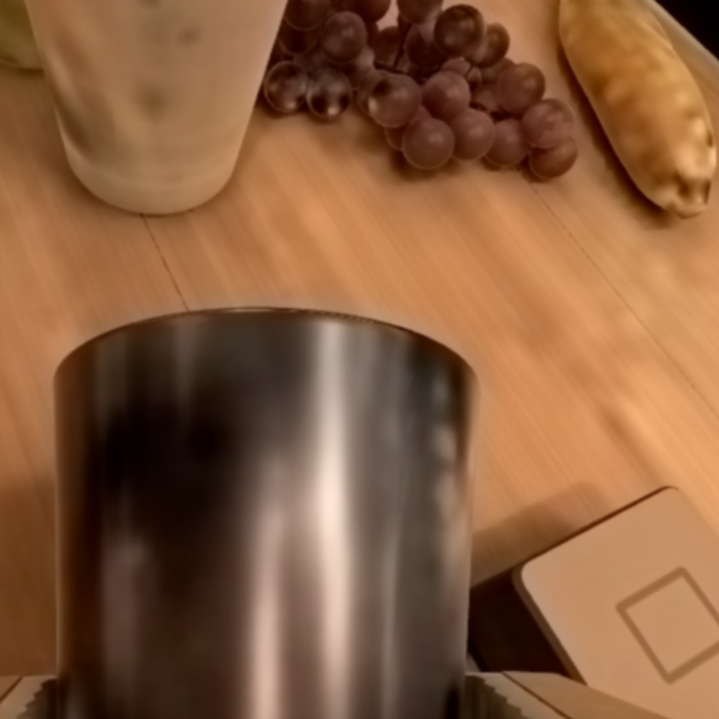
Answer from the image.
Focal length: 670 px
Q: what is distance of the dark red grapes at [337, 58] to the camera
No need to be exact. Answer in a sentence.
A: The depth is 10in.
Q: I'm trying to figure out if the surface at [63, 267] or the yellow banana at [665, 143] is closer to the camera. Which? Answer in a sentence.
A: The nearer one is the surface at [63, 267].
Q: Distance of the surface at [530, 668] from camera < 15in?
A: yes
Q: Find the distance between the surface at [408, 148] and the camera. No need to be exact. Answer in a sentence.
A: It's about 10in away.
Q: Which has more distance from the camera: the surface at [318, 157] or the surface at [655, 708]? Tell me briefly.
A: Probably the surface at [318, 157].
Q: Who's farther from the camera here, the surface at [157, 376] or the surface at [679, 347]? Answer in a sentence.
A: The surface at [679, 347] is deeper.
